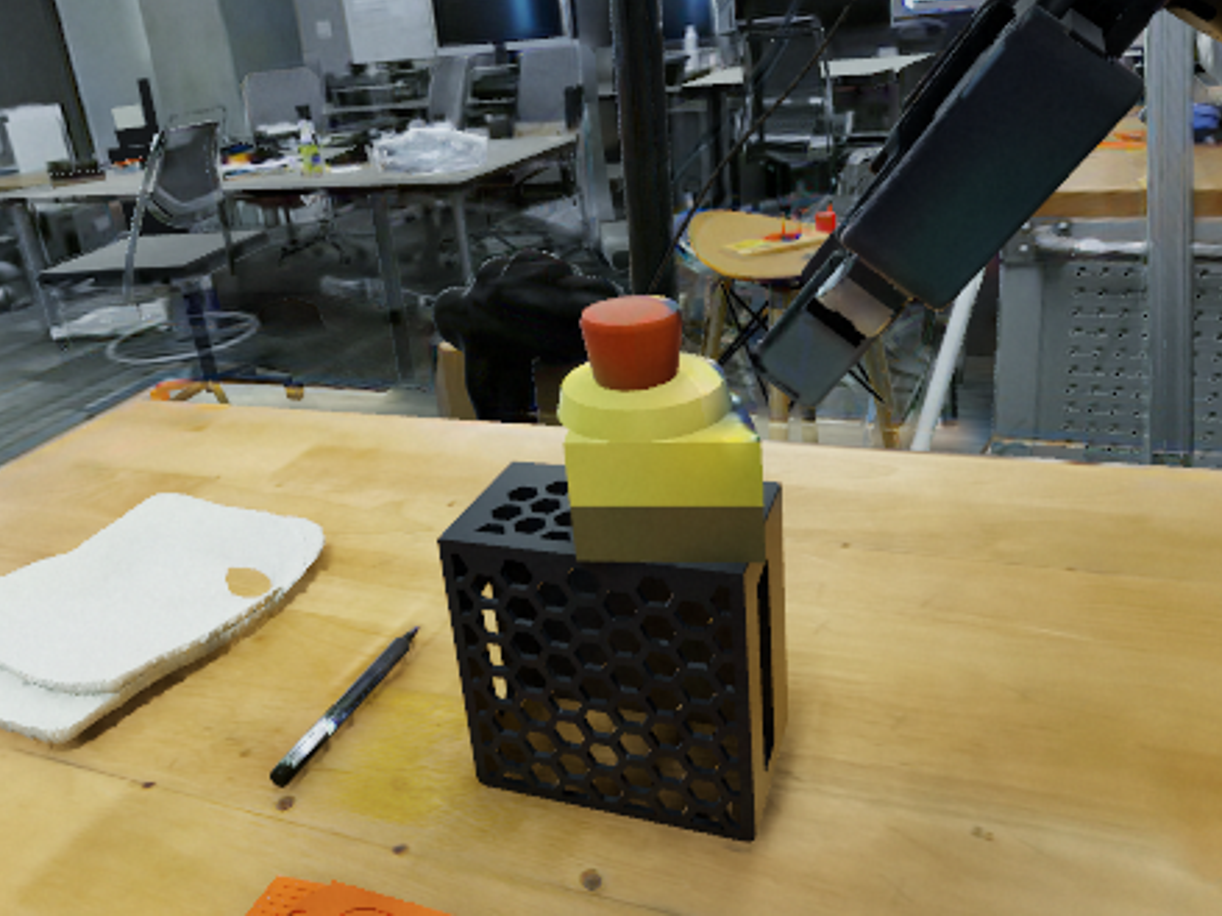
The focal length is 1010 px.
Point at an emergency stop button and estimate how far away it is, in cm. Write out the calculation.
Location: (658, 432)
Opposite edges: (654, 295), (664, 561)
Apparent span = √((664 - 654)² + (561 - 295)²) = 266 px
Real span ≈ 10.5 cm
Distance = focal length · real span / apparent span = 1010 · 10.5 / 266 = 39.9 cm
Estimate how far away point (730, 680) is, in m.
0.490
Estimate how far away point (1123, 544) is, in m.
0.620
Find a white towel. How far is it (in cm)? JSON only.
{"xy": [34, 630], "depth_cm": 62.2}
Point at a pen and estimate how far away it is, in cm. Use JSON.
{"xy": [329, 716], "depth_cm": 52.4}
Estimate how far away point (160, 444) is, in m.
0.935
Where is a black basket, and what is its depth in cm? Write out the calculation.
Location: (669, 633)
Opposite edges: (453, 636), (787, 664)
Apparent span = √((787 - 453)² + (664 - 636)²) = 335 px
Real span ≈ 15.3 cm
Distance = focal length · real span / apparent span = 1010 · 15.3 / 335 = 46.1 cm
